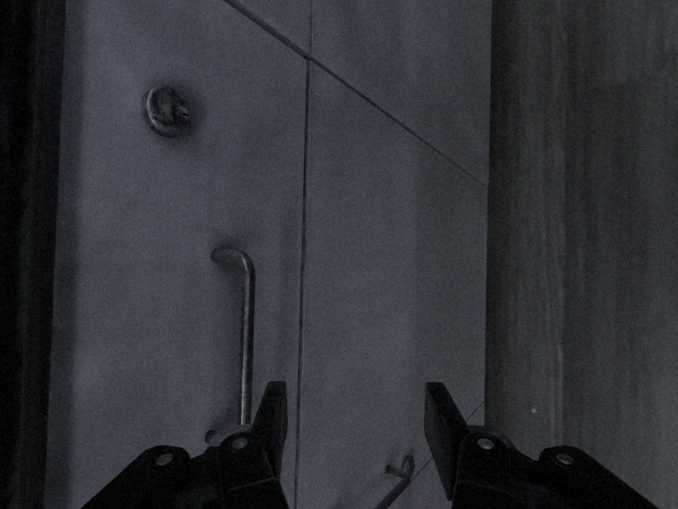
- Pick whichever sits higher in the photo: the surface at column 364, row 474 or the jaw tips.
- The jaw tips
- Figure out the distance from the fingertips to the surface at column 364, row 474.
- 256 mm
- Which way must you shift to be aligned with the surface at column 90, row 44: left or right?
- Left
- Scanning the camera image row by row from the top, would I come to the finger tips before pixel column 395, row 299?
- No
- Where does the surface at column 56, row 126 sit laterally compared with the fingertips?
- 122 mm to the left
